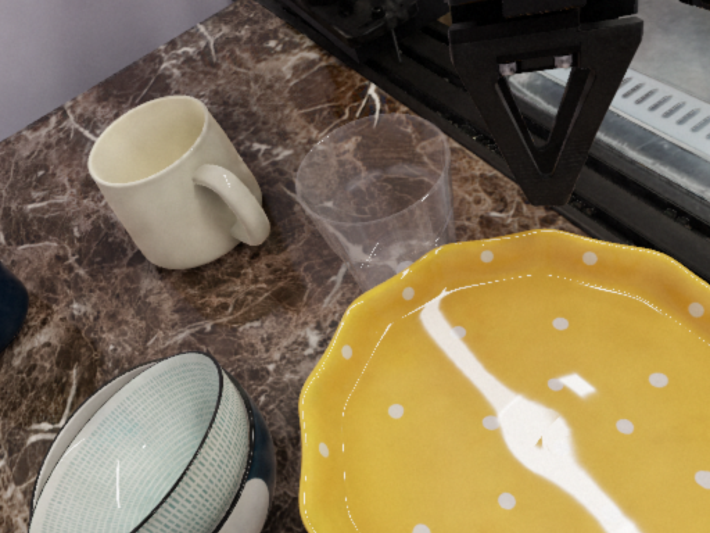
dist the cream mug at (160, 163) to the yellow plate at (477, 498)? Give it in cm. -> Approximately 36.0 centimeters.
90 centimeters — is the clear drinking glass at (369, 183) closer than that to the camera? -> Yes
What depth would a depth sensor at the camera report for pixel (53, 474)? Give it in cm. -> Its depth is about 30.5 centimeters.
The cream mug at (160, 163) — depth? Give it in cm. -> Roughly 48.8 centimeters from the viewpoint.
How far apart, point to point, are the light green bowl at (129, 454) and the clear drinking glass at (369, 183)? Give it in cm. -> Just about 20.4 centimeters.
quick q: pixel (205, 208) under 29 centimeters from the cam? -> No
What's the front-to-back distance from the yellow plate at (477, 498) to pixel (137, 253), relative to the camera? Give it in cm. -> Something like 24.3 centimeters.
